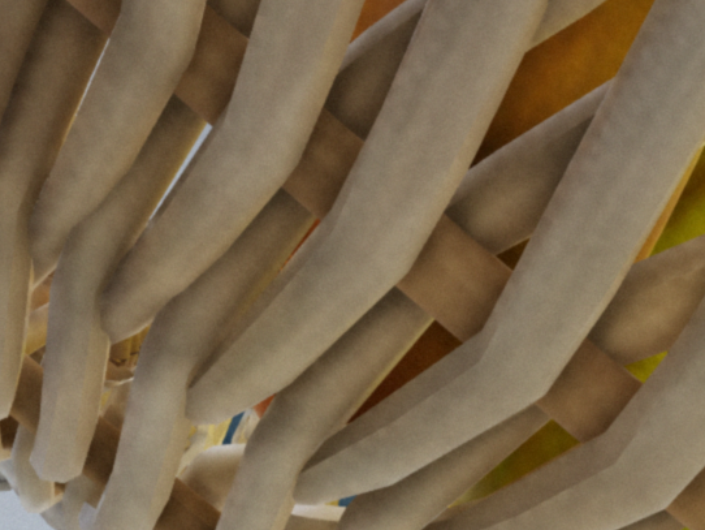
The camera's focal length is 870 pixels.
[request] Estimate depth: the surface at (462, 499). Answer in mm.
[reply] 88 millimeters.
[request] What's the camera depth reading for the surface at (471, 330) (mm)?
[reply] 36 millimeters.
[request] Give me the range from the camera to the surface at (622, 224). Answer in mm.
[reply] 30 millimeters.
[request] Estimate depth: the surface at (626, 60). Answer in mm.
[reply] 30 millimeters.
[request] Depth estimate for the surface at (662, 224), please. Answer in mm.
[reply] 76 millimeters.
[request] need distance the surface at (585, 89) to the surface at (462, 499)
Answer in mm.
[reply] 44 millimeters.
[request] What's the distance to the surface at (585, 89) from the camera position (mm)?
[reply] 64 millimeters.
